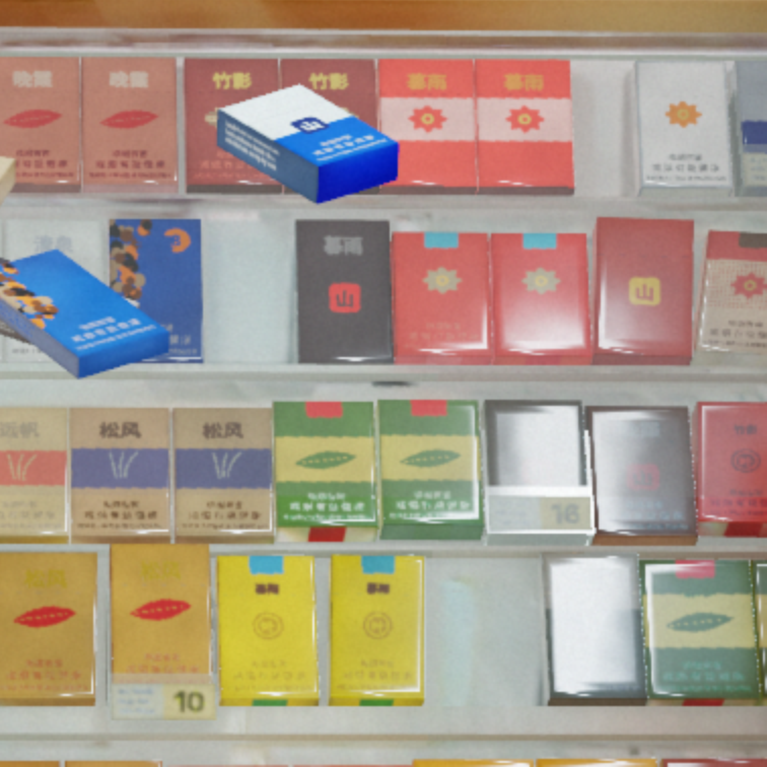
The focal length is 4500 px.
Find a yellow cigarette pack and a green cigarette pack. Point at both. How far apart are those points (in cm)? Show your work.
Yellow cigarette pack: at (390, 652), depth ≈ 241.5 cm
Green cigarette pack: at (701, 603), depth ≈ 243.4 cm
Offset in the image plane ≈ 17.1 cm
Depth offset = 243.4 − 241.5 = 1.9 cm
Distance = √(offset in the image plane² + depth offset²) = √(17.1² + 1.9²) = 17.2 cm
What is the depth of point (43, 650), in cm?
240.8
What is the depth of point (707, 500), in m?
2.459
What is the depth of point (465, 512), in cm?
245.0
